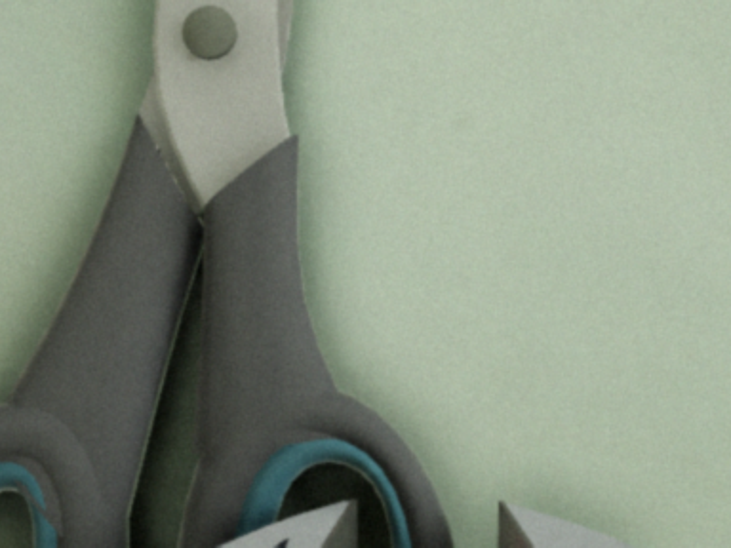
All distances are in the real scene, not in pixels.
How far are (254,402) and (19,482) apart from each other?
0.108ft

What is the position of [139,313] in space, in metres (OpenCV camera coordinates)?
(-0.031, 0.005, 0.121)

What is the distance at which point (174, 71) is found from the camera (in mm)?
127

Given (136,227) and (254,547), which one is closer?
(254,547)

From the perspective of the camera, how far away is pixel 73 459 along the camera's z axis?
117mm

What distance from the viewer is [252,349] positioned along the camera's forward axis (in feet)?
0.387

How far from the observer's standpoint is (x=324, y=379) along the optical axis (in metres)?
0.119

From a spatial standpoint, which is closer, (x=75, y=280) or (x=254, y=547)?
(x=254, y=547)

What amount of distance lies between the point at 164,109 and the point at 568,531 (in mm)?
80

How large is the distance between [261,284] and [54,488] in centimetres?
3.9

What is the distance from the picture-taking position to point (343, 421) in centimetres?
11.6

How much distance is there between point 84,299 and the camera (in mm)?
122

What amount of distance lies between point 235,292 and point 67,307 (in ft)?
0.079

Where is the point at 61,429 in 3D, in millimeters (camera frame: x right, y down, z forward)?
(-41, 21, 118)

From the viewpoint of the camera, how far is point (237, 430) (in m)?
0.117

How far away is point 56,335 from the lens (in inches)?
4.77
